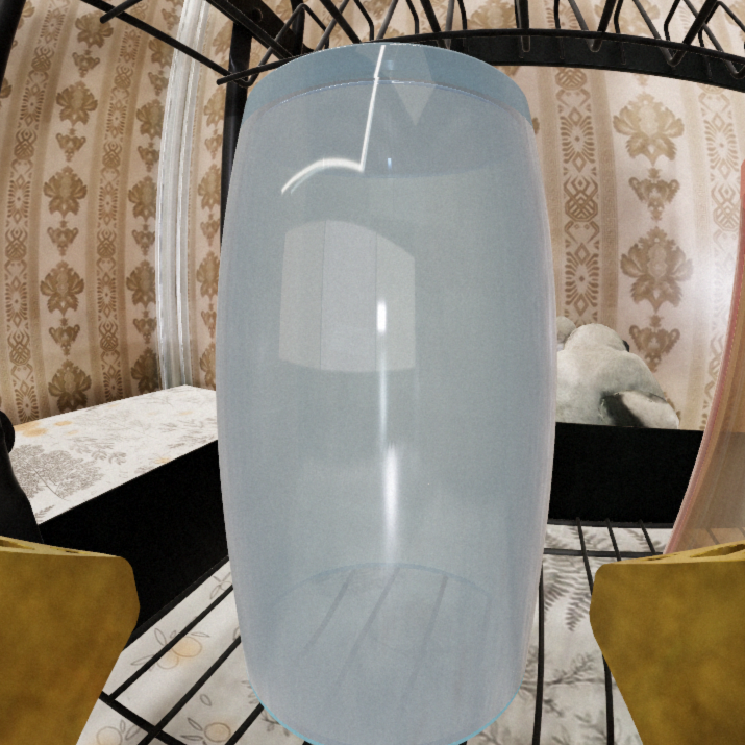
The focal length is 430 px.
Would you say the black dish rack @ <153, 507> is less than 8.2 inches from the gripper's fingertips? Answer yes or no. yes
Please say if pixel <597, 269> is on the left or right of the tool. right
Camera distance of pixel <453, 42>? 5.9 inches
Compute the distance along the gripper's forward axis from the finger tips to pixel <580, 78>. 9.4 inches
What horizontal-and-vertical displacement aligns the gripper with pixel <580, 78>? 7.5 inches right; 12.9 inches up
